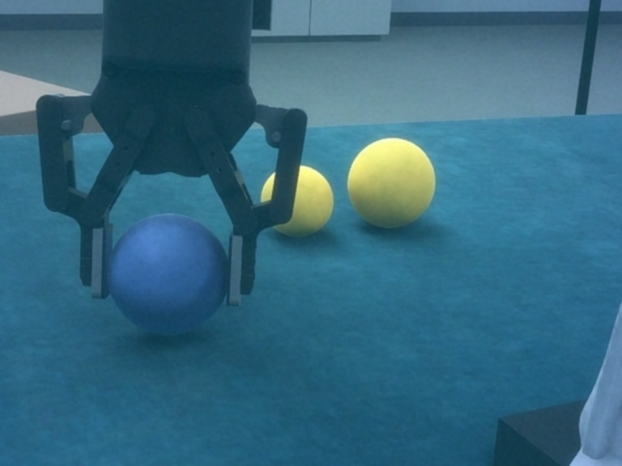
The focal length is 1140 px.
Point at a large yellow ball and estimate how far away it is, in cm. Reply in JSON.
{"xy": [390, 170], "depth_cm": 76.4}
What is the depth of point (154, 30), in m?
0.540
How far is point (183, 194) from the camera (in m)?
0.849
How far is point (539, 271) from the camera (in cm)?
73.3
